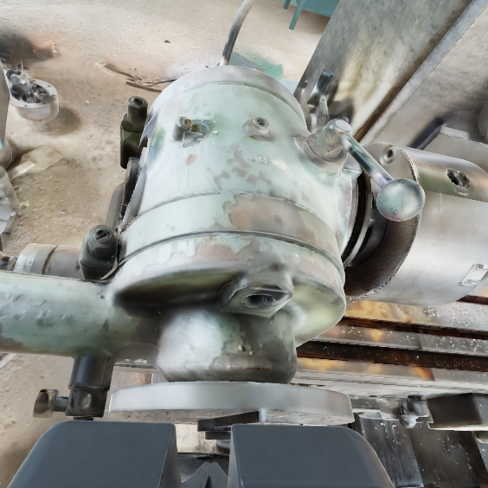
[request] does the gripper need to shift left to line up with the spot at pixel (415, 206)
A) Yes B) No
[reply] B
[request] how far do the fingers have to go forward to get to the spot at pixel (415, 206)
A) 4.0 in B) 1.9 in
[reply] B
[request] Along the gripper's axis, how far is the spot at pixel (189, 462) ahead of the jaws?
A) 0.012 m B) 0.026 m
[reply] B
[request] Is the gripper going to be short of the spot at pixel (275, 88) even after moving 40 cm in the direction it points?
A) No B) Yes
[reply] A
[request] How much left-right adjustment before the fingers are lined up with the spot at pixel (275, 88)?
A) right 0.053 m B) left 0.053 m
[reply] A
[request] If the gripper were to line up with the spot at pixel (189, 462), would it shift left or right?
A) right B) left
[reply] B
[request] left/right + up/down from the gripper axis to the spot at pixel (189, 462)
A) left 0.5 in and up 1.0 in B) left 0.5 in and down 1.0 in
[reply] B
